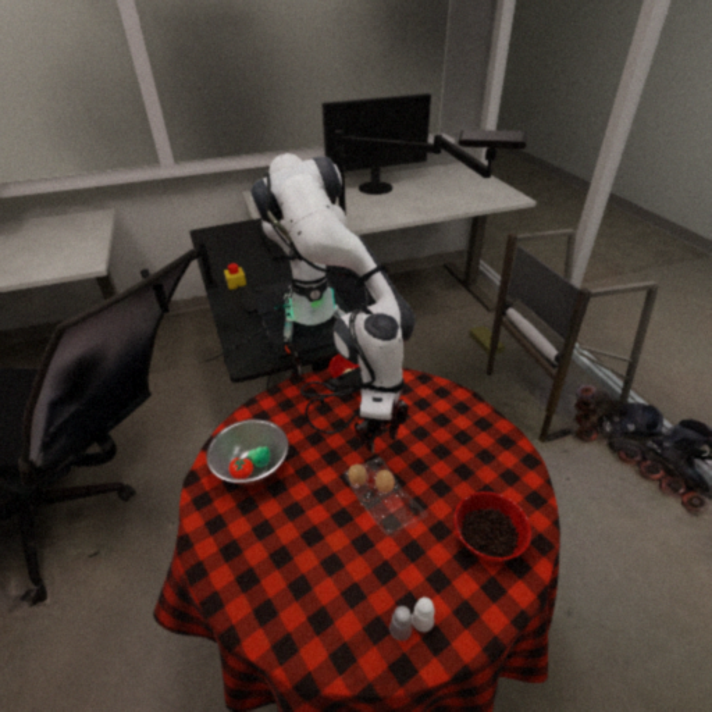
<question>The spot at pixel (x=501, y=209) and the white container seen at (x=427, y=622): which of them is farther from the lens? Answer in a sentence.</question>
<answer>Of the spot at pixel (x=501, y=209) and the white container seen at (x=427, y=622), the more distant from the viewpoint is the spot at pixel (x=501, y=209).</answer>
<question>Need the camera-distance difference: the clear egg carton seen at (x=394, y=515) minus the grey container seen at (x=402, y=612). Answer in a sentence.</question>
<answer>From the viewpoint, the clear egg carton seen at (x=394, y=515) is farther than the grey container seen at (x=402, y=612) by approximately 0.8 feet.</answer>
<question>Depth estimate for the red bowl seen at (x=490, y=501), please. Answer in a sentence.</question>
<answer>From the look of it, the red bowl seen at (x=490, y=501) is 3.6 feet from the camera.</answer>
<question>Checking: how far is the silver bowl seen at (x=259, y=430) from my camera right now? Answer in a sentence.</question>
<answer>The depth of the silver bowl seen at (x=259, y=430) is 4.1 feet.</answer>
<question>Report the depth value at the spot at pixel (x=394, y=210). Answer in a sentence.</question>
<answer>From the look of it, the spot at pixel (x=394, y=210) is 8.4 feet from the camera.</answer>
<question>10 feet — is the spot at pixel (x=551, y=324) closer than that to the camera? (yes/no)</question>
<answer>Yes.</answer>
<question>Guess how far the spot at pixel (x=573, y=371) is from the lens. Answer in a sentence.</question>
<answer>From the look of it, the spot at pixel (x=573, y=371) is 8.6 feet from the camera.</answer>
